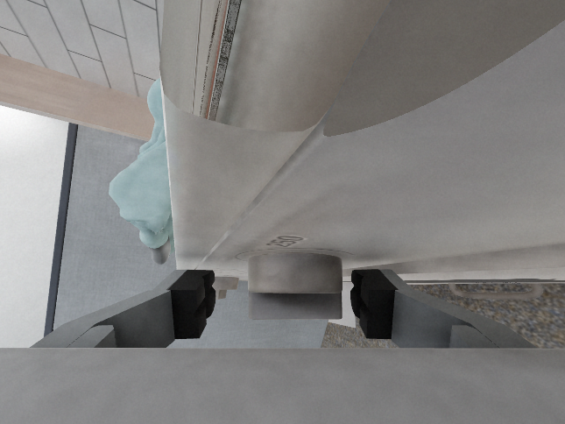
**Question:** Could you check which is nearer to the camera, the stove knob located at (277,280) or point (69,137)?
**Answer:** Going with the stove knob located at (277,280).

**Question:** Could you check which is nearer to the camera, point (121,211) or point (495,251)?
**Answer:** Going with point (495,251).

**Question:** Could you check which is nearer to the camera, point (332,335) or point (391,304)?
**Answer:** Going with point (391,304).

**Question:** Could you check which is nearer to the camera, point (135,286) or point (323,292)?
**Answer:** Going with point (323,292).

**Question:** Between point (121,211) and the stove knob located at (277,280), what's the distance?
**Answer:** About 7.8 centimeters, straight-line.

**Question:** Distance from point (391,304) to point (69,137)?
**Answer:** Close to 57.9 centimeters.

